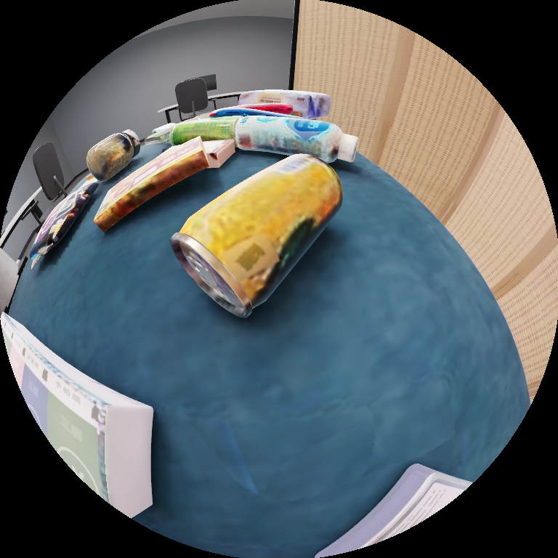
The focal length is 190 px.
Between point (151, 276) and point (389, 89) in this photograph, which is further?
point (389, 89)

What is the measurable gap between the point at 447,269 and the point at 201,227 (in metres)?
0.20

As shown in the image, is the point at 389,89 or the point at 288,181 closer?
the point at 288,181

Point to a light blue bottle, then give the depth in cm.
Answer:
(285, 141), 21.4 cm

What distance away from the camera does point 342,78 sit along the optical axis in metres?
0.56

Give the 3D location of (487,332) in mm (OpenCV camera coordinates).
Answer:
(194, 50, 100)

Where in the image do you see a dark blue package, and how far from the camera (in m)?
(81, 197), 0.182 m

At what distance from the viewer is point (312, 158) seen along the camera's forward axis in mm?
110

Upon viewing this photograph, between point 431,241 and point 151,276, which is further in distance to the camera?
point 431,241

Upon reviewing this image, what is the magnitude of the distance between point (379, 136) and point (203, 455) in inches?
44.96

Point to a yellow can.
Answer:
[256, 213]

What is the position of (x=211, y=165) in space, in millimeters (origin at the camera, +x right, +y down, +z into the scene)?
(-92, -154, 221)

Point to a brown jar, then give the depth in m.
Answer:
[106, 152], 0.204 m

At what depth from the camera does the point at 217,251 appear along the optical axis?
0.233 feet

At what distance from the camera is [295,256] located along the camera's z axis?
0.318 ft

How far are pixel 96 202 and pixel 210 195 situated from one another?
248 millimetres

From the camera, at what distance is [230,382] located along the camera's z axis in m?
0.09

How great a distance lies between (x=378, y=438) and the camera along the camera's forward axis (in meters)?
0.07

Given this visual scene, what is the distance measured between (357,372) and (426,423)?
6.5 cm

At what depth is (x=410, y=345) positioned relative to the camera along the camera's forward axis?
10.2 cm

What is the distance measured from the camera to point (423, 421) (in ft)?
0.24
